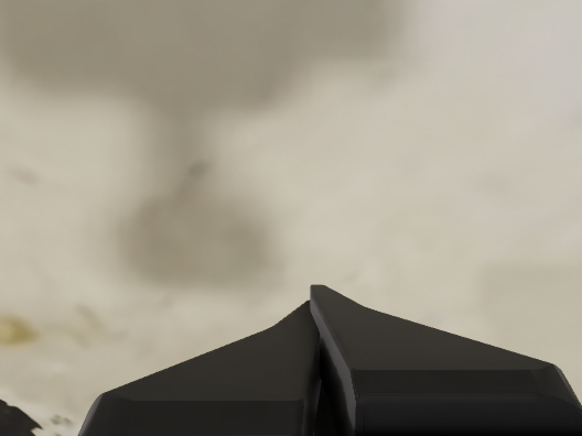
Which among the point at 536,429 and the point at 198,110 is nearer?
the point at 536,429

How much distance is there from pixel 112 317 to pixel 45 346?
0.091 feet

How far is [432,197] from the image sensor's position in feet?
0.718

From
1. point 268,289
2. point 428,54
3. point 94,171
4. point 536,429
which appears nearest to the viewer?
point 536,429

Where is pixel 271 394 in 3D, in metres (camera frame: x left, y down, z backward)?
(0.002, 0.016, -0.066)

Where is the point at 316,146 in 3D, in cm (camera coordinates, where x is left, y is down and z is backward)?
(-0.7, -2.0, -21.0)

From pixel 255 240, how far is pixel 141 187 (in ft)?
0.124

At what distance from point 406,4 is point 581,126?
62 millimetres

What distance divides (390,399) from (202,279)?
18.1 centimetres

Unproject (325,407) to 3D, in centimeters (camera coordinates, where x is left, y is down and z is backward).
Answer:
(-0.6, 3.1, -12.2)

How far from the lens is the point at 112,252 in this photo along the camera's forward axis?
0.232 m

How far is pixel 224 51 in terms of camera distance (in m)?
0.195

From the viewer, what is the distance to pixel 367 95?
0.660 ft

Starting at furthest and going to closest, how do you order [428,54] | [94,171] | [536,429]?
[94,171], [428,54], [536,429]

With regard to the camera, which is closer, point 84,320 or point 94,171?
point 94,171

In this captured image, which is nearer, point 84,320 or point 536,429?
point 536,429

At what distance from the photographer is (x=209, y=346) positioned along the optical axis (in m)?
0.253

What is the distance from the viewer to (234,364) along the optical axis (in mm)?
79

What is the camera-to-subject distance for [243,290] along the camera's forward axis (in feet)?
0.785

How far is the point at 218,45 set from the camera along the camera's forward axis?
0.637 ft

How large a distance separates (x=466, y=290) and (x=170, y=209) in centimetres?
9.8

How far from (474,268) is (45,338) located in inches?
5.67

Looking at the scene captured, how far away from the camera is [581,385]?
26.2cm
